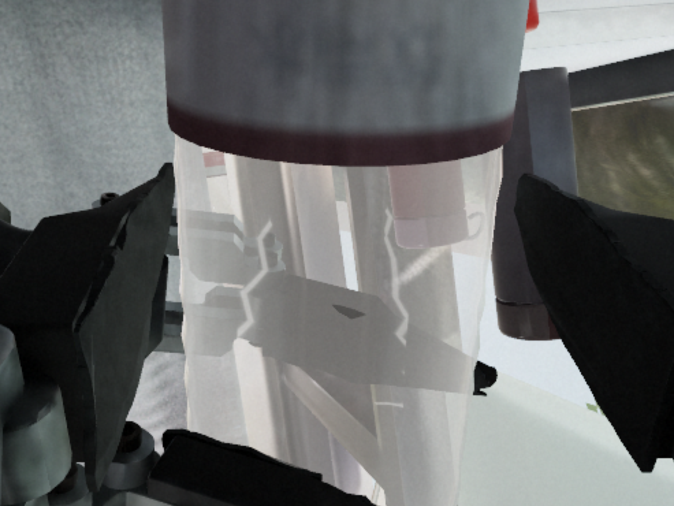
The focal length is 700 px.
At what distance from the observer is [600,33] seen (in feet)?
1.286

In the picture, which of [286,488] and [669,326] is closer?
[669,326]

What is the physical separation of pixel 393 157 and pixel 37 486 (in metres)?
0.064

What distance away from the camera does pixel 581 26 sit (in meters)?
0.386

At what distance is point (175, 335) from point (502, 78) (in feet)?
0.403

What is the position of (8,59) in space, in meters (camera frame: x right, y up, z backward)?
(-0.247, 0.146, -0.519)

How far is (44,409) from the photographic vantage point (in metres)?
0.068

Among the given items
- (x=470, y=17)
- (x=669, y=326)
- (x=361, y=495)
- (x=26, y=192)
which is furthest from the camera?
(x=26, y=192)

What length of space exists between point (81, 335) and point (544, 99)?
0.488 meters

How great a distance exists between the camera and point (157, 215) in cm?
11.5

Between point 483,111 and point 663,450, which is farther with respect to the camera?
point 483,111

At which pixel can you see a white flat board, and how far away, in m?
(617, 26), 0.396 m

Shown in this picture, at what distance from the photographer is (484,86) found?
0.107 metres

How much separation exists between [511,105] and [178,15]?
5.6 centimetres

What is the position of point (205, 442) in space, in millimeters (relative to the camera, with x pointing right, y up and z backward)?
(-24, -35, -128)

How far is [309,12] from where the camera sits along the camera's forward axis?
9.5 cm

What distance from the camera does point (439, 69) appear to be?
10.1 centimetres

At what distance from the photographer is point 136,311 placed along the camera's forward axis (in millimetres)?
98
